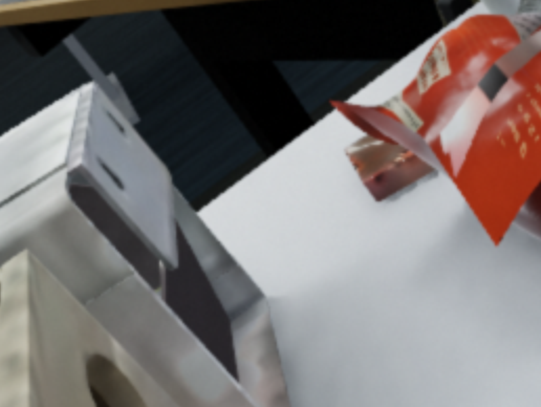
Q1. What distance separates the point at (193,363) from the camera, in cm? Reply in plain English.
A1. Somewhere near 31.0 centimetres.

Q2. What distance separates the point at (382,267) from the camera, in cm? Reply in plain English.
A2. Somewhere near 40.1 centimetres.

Q3. What distance separates the point at (286,338) from the camera, in cm? Reply in plain English.
A3. Somewhere near 40.3 centimetres.

Q4. What distance separates the point at (214,206) from the camera, in cm? Reply in plain English.
A4. Somewhere near 54.9 centimetres.

Q5. What distance separates the point at (147,236) from the camera, in cm? Reply in plain English.
A5. Somewhere near 30.7 centimetres.

Q6. What distance separates the point at (198,357) from the camera, in cm? Reply in plain English.
A6. Somewhere near 30.9 centimetres.

Q7. How far apart are the point at (382,267) and the point at (286,338) in real space, point to point, in cm? Reply in plain English.
A7. Straight line: 5.5 centimetres.

